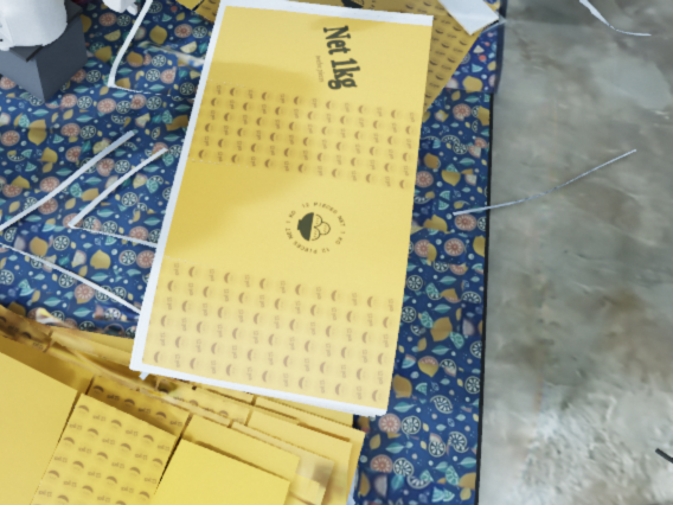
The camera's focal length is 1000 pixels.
> I'm wondering whether the yellow box sheet at (289, 245) is less wide than 0.81 metres.
yes
> Which one is closer up, the white strip at (70, 179) or the yellow box sheet at (289, 245)? Tell me briefly.
The yellow box sheet, by the look of it.
